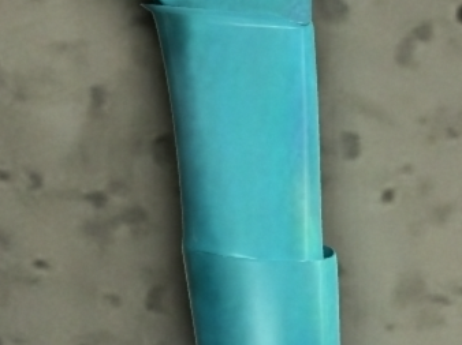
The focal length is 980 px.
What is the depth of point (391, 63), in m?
0.139
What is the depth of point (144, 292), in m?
0.150
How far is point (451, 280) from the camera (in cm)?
14.7
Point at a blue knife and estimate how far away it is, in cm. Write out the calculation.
Position in the image: (256, 206)
Edges: (191, 307), (338, 296)
Span in the image = sqrt((338 - 191)^2 + (307 - 296)^2) = 147 px
Physical span: about 2.1 cm
Distance = focal length * physical span / span in the image = 980 * 2.1 / 147 = 14.0 cm
